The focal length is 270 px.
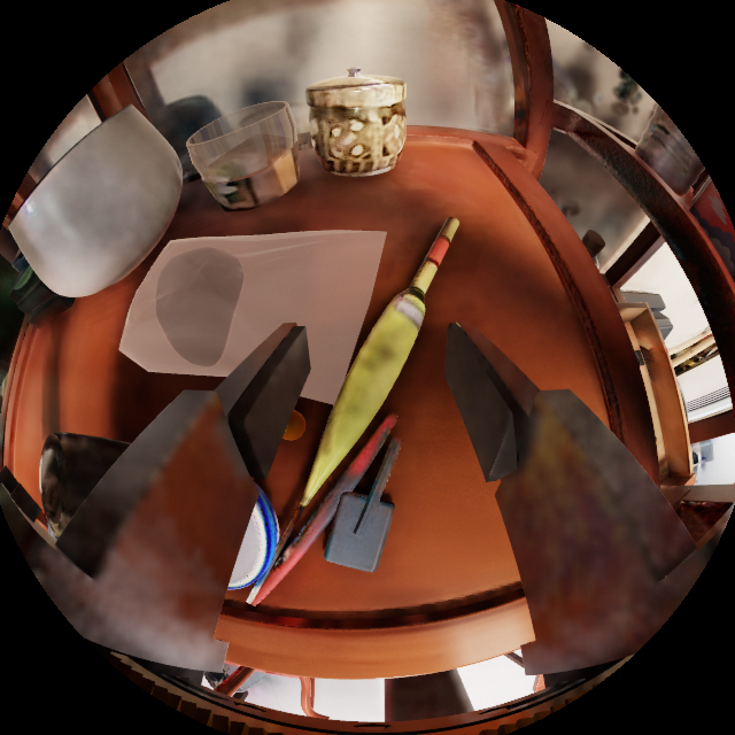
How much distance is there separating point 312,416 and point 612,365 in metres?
0.134

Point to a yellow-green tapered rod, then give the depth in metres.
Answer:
[397,322], 0.094 metres

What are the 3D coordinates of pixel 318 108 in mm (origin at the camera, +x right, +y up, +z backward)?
(-27, 145, -100)

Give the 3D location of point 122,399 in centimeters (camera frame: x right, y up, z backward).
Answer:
(-12.7, -1.6, -9.9)

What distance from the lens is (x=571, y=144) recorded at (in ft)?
0.580

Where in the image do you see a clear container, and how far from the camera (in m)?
[238, 168], 0.104 m

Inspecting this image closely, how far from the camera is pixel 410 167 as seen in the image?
149mm

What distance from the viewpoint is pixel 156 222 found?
11.3cm

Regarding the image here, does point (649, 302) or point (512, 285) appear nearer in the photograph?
point (512, 285)

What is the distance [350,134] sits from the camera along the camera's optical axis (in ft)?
0.364

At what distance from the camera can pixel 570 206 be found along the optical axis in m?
0.269

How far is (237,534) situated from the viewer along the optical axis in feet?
0.114

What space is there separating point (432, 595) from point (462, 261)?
140mm

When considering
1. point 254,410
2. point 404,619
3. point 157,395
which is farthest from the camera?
point 157,395

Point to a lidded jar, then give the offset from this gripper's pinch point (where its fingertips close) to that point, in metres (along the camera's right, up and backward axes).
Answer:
[337,146], offset (-0.020, 0.122, -0.043)

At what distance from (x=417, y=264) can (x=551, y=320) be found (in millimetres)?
69

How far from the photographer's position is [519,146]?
6.36 inches

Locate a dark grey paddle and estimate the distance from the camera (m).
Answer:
[350, 546], 0.073 m

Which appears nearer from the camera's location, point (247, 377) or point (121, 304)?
point (247, 377)

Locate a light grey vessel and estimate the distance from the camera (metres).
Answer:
(123, 203), 0.083 metres

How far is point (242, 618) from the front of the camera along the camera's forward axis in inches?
2.41

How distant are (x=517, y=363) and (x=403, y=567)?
88 millimetres
